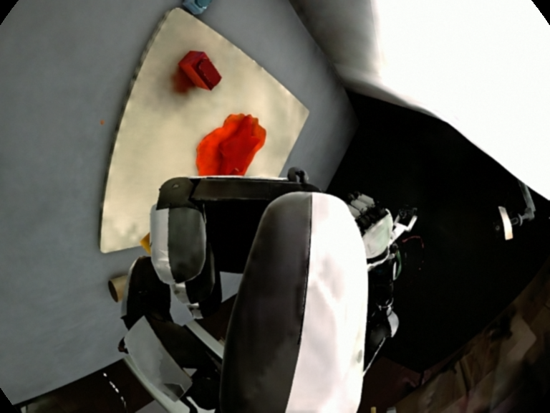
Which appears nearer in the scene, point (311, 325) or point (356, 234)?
point (311, 325)

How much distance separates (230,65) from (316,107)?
25.3 centimetres

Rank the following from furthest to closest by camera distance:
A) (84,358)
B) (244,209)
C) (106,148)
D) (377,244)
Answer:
(377,244)
(84,358)
(106,148)
(244,209)

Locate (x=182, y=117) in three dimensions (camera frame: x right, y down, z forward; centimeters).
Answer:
(-8.2, -7.9, 18.0)

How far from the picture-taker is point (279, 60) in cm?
24.8

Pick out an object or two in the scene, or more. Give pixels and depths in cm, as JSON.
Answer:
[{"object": "red toy brick", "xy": [202, 77], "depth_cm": 15.0}, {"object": "orange dough", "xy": [205, 156], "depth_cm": 22.7}, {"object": "cream board", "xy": [170, 116], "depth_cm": 16.9}]

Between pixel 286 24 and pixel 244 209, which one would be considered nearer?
pixel 244 209

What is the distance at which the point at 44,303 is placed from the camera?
12.6 centimetres

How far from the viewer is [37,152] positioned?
9.0 centimetres

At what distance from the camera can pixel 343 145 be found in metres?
0.71

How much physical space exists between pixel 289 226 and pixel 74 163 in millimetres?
168

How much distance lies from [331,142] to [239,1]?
48.0cm

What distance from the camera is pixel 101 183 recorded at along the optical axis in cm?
15.0

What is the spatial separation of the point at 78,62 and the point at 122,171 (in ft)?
0.31

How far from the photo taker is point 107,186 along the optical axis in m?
0.15

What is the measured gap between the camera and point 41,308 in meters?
0.12

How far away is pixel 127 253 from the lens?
0.21m

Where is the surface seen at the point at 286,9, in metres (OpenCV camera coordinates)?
(0.013, -0.233, 0.197)
